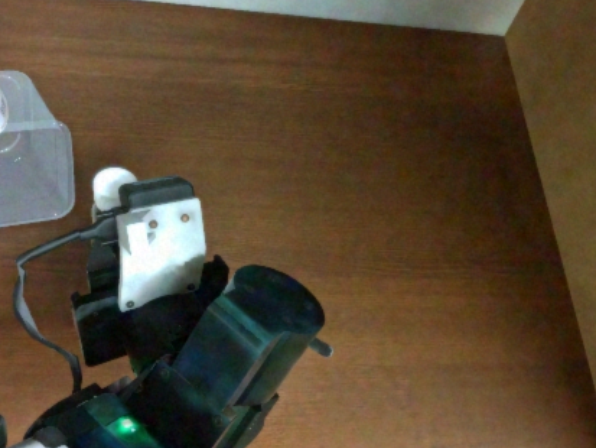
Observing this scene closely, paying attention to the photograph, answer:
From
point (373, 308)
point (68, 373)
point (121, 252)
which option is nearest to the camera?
point (121, 252)

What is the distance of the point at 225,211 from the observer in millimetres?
631

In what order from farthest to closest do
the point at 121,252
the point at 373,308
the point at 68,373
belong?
the point at 373,308 → the point at 68,373 → the point at 121,252

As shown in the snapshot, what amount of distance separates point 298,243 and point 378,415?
209 mm

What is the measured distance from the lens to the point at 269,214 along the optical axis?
0.633 m

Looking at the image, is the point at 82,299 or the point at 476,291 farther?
the point at 476,291

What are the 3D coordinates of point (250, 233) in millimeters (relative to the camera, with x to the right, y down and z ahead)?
(-52, 11, 619)

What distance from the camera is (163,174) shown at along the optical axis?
2.133 ft

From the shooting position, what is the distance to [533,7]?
734 mm

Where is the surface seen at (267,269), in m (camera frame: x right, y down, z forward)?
(-0.017, 0.027, 0.319)

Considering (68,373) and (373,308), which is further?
(373,308)

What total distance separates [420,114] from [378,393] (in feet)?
1.262

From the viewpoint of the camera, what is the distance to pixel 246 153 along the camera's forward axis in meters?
0.673

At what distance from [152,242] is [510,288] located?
1.426 ft

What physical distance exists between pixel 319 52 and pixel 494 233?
354mm

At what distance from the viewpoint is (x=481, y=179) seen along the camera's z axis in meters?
0.679

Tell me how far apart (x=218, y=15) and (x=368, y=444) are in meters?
0.608

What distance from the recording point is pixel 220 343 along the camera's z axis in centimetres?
27.2

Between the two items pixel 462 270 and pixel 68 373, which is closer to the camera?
pixel 68 373

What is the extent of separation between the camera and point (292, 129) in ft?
2.286

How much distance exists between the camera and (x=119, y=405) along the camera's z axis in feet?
0.929

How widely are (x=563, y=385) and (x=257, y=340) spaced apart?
43.9cm

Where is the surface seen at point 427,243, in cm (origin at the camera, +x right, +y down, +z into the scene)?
(15.7, 2.4, 62.7)
